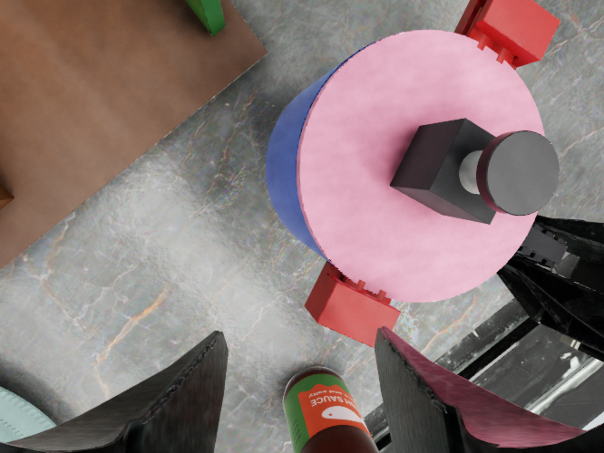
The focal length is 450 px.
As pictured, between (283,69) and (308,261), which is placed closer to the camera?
(283,69)

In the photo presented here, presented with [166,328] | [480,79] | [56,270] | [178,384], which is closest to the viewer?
[178,384]

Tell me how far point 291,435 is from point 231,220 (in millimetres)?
147

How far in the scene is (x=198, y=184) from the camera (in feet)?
0.977

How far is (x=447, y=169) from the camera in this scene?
14.5 centimetres

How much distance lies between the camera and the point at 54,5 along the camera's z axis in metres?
0.247

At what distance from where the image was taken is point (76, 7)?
0.818 feet

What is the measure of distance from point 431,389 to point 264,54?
235 mm

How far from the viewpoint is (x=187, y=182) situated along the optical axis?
296mm

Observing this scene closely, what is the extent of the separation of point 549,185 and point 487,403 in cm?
7.7

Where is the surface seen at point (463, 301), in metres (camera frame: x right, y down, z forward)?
(0.126, 0.058, 0.354)

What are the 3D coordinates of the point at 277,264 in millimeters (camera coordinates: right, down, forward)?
(-18, 27, 320)

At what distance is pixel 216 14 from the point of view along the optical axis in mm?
237

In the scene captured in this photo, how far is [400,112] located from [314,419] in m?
0.202

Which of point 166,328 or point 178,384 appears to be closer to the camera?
point 178,384

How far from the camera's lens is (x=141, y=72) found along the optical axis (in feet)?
0.862

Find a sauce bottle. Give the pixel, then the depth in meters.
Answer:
[308, 397], 0.306 meters

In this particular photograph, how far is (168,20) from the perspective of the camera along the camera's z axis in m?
0.259
